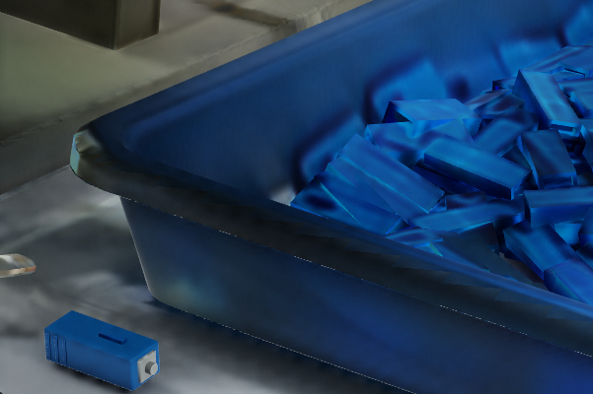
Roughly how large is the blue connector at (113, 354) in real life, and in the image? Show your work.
Actual size ≈ 2.5 cm
Endpoints: (44, 328), (159, 371)
Size in pixels = sqrt((159 - 44)^2 + (371 - 328)^2) = 123 px
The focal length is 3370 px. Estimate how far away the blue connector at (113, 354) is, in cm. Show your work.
Distance = focal length * actual size / size in pixels = 3370 * 2.5 / 123 = 68.5 cm
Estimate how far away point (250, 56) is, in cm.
72.7
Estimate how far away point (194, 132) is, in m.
0.706
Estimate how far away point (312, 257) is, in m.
0.650
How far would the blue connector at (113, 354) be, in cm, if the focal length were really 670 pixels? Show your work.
Distance = focal length * actual size / size in pixels = 670 * 2.5 / 123 = 13.6 cm
